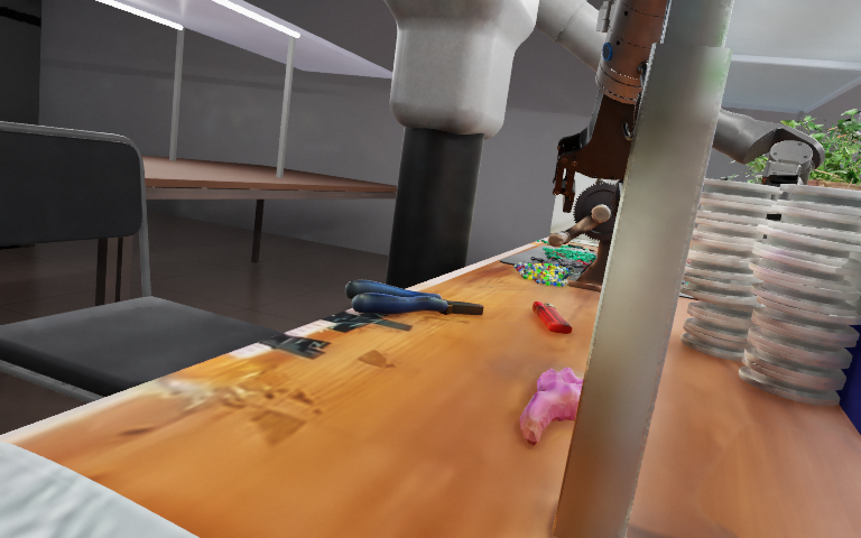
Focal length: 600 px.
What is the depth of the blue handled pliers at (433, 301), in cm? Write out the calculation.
Actual size ≈ 12.6 cm
Opposite edges: (346, 294), (484, 306)
Apparent size = √((484 - 346)² + (306 - 294)²) = 139 px
Distance = focal length · actual size / apparent size = 600 · 12.6 / 139 = 54.4 cm
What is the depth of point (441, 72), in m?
0.86
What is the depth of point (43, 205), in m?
1.23
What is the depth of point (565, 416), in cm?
33.3
